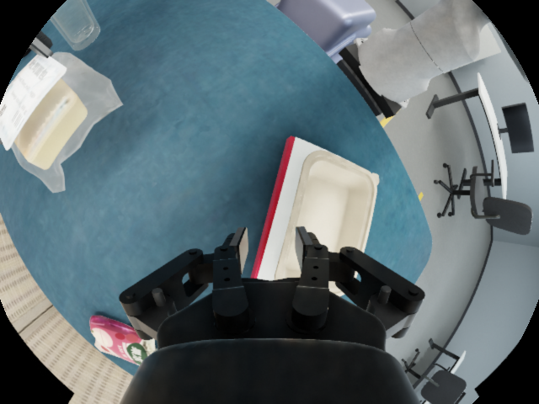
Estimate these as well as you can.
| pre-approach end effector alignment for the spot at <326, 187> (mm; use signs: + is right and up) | +80, +22 |
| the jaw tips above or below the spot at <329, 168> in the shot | below |
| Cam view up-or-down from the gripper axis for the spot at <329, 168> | up |
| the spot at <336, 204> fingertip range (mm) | 167 |
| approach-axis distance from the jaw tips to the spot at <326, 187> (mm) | 135 |
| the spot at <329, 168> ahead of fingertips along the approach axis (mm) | 114 |
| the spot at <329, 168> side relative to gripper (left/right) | right |
